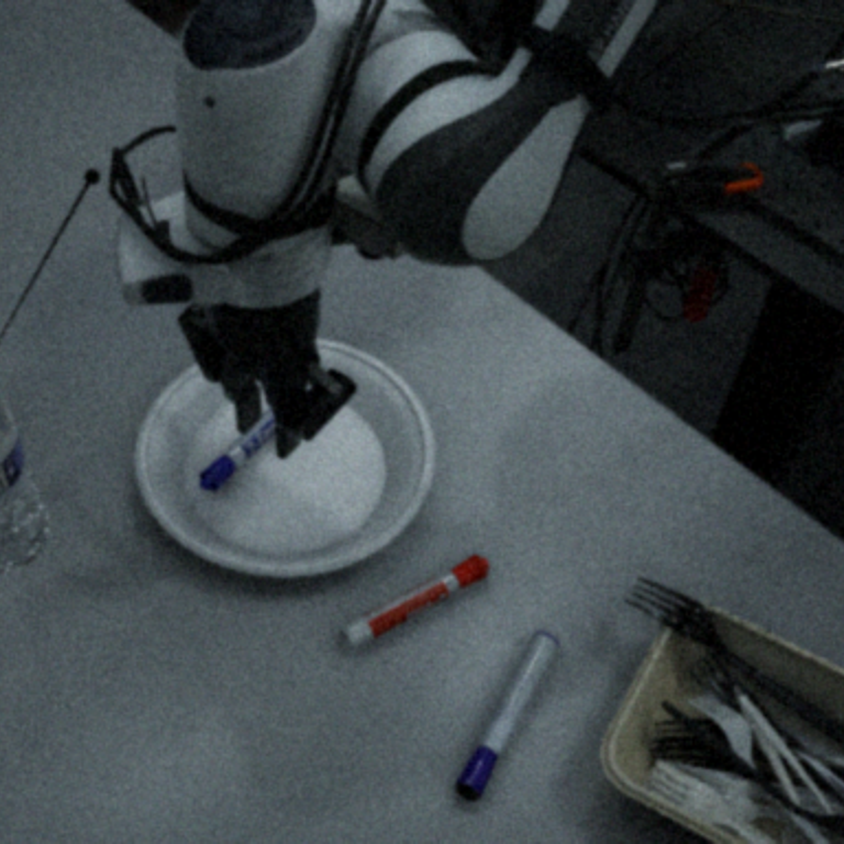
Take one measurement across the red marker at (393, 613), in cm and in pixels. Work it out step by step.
Physical size ≈ 9.2 cm
Edges: (343, 641), (457, 579)
Size in the image = √((457 - 343)² + (641 - 579)²) = 130 px
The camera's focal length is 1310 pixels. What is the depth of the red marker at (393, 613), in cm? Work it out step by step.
Distance from the camera = focal length · physical size / size in the image = 1310 · 9.2 / 130 = 92.7 cm
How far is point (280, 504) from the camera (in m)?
0.985
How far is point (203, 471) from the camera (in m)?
0.982
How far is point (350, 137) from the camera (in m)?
0.726
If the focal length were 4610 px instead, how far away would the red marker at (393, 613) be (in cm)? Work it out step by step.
Distance from the camera = focal length · physical size / size in the image = 4610 · 9.2 / 130 = 326.2 cm
